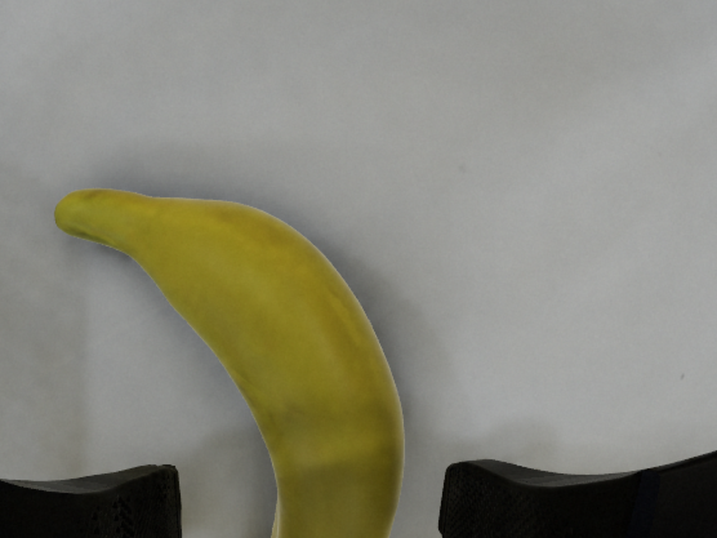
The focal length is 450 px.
Relative to my fingers, the spot at pixel column 152, row 364 is on my left.
In the wrist camera image, the vertical offset of the spot at pixel column 152, row 364 from the gripper's pointing line is 3.3 cm up.
The fingertips would draw even with the spot at pixel column 152, row 364 after a forward move of 2.5 cm.
The camera's distance to the spot at pixel column 137, row 328 comes out to 12.5 cm.
From where the picture was taken, the spot at pixel column 61, row 413 is about 13.1 cm away.
Relative to the gripper, the spot at pixel column 137, row 328 is on the left.
To point right at the spot at pixel column 61, row 413, I need to shift 8.4 cm to the left and 1.4 cm up.
